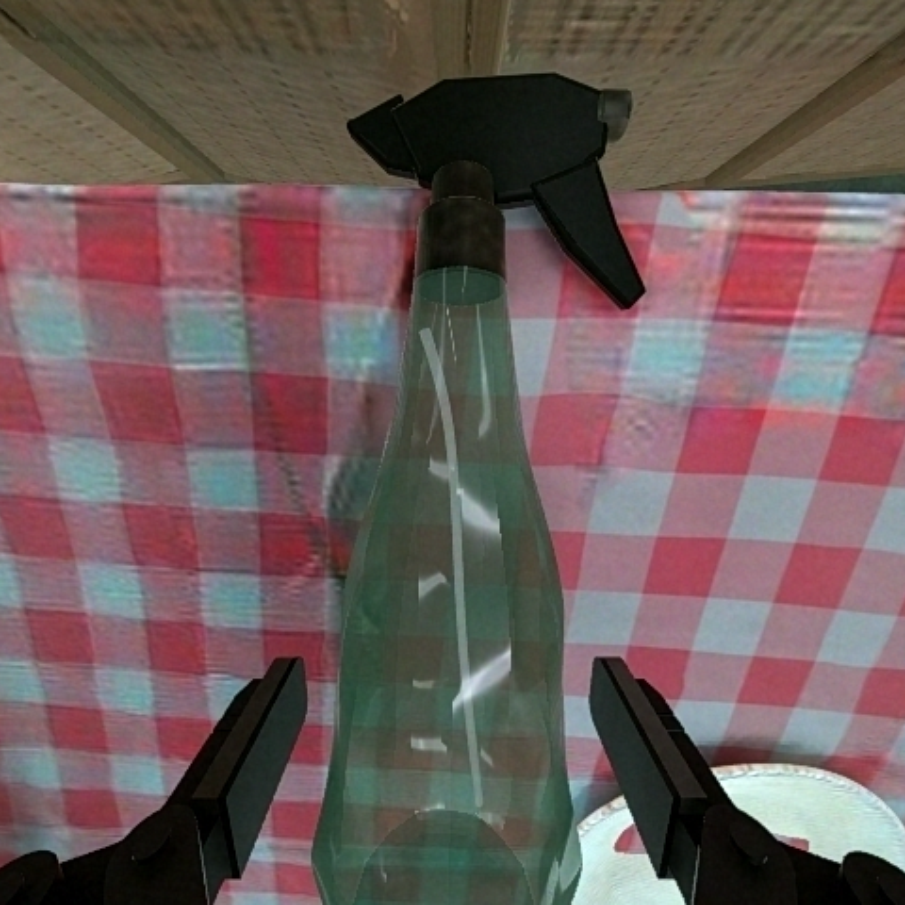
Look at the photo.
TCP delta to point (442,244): left: 2 millimeters, up: 128 millimeters, forward: 27 millimeters
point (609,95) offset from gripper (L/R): right: 50 millimeters
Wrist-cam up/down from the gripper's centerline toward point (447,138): up
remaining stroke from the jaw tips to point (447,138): 41 millimeters
